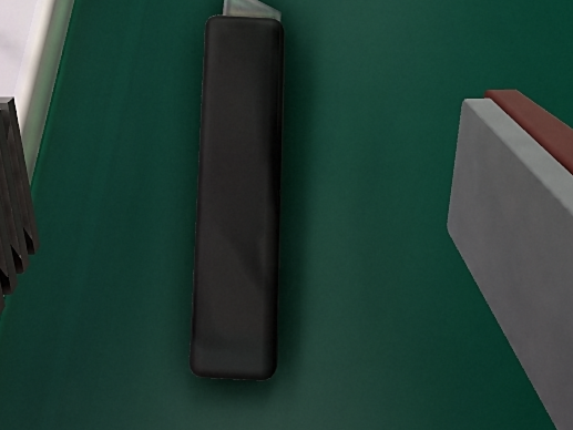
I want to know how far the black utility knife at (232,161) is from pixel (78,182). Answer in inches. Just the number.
1.9
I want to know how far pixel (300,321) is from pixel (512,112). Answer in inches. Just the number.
4.8
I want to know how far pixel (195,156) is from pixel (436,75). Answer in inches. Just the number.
3.0
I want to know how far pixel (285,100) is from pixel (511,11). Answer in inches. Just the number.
3.0
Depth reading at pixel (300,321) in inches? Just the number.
7.0
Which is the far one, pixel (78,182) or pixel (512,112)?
pixel (78,182)
